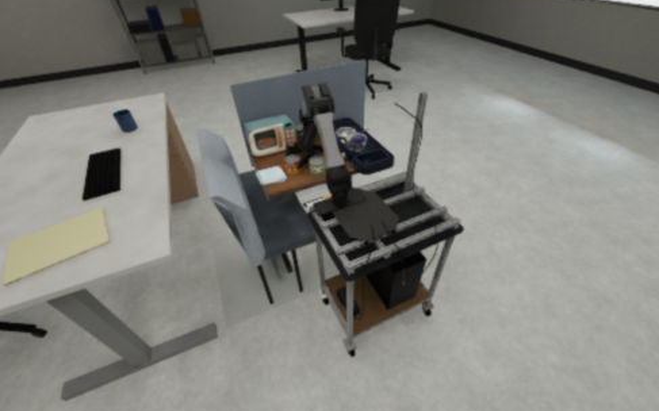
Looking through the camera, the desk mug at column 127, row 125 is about 1.57 m away.
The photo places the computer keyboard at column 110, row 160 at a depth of 1.36 m.
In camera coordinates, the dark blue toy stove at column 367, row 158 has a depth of 1.35 m.
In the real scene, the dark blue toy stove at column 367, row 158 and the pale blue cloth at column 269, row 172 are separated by 0.45 m, point to point.
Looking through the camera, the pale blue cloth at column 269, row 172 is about 1.31 m away.
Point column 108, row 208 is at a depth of 1.14 m.
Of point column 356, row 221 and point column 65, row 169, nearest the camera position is point column 356, row 221.
